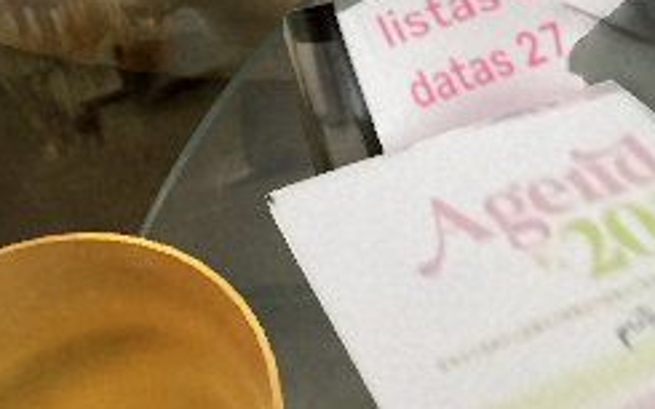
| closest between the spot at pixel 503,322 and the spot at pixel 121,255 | the spot at pixel 121,255 |
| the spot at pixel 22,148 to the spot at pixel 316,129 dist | 59.9cm |
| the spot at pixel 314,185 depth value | 21.0cm |
